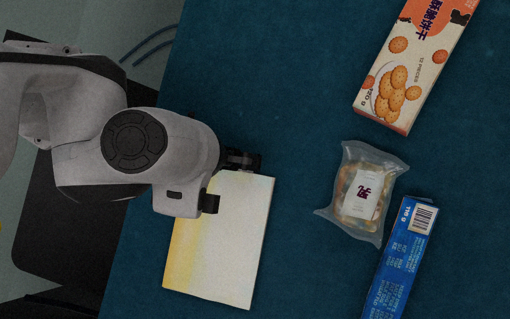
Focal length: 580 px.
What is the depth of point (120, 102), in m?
0.698
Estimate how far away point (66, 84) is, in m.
0.644
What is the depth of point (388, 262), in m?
0.827
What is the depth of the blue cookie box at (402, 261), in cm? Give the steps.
Actual size ≈ 5.3 cm
Edge pixels: (382, 254), (418, 267)
Size in the image = √((418 - 382)² + (267 - 254)²) = 38 px
Depth = focal length · actual size / size in the image = 580 · 5.3 / 38 = 80.9 cm
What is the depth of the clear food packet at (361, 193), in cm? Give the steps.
Actual size ≈ 13.2 cm
Edge pixels: (346, 232), (379, 149)
Size in the image = √((379 - 346)² + (232 - 149)²) = 89 px
Depth = focal length · actual size / size in the image = 580 · 13.2 / 89 = 86.0 cm
